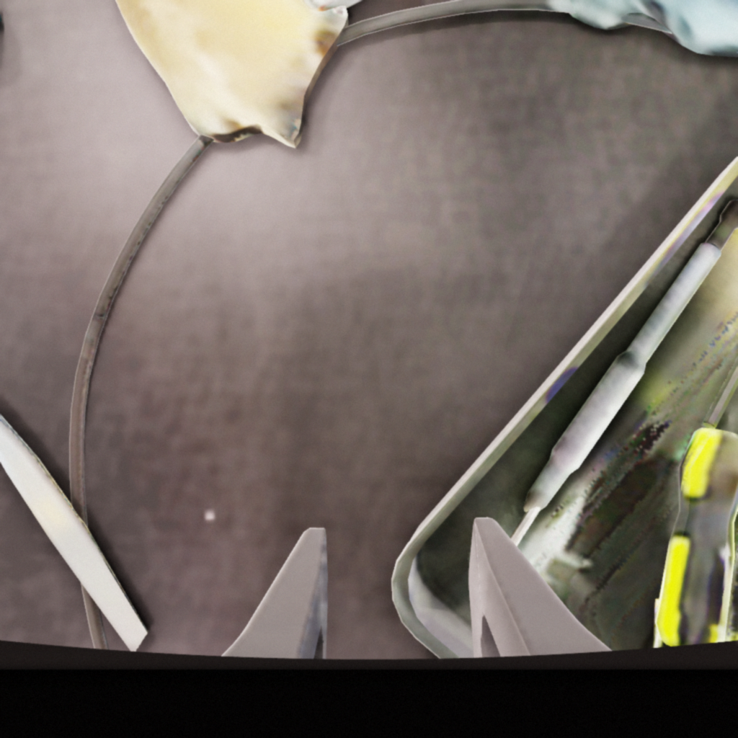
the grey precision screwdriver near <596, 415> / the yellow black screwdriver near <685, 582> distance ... 4.4 cm
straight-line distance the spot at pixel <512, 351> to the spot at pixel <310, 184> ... 7.1 cm
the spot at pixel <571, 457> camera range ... 20.4 cm
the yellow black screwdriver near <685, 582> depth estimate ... 19.3 cm
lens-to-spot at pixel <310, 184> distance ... 22.4 cm
